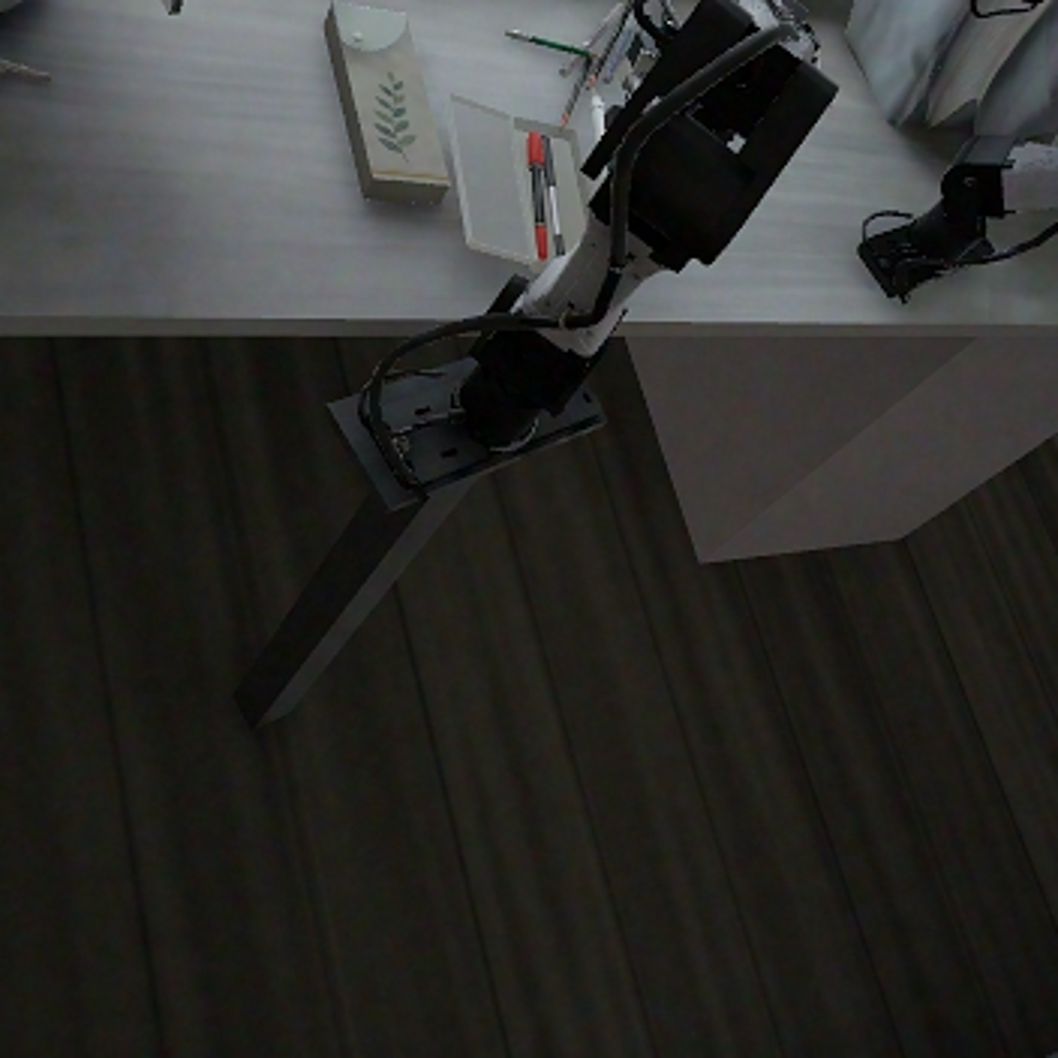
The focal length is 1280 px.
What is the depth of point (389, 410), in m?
0.98
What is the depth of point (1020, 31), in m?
1.55
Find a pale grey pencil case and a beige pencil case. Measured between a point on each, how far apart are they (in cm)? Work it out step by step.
Pale grey pencil case: pixel (485, 211), depth ≈ 112.7 cm
Beige pencil case: pixel (362, 37), depth ≈ 112.5 cm
Gap across the image ≈ 18.7 cm
Depth gap = 112.7 − 112.5 = 0.2 cm
Distance = √(gap across the image² + depth gap²) = √(18.7² + 0.2²) = 18.7 cm
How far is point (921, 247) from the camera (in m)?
1.40
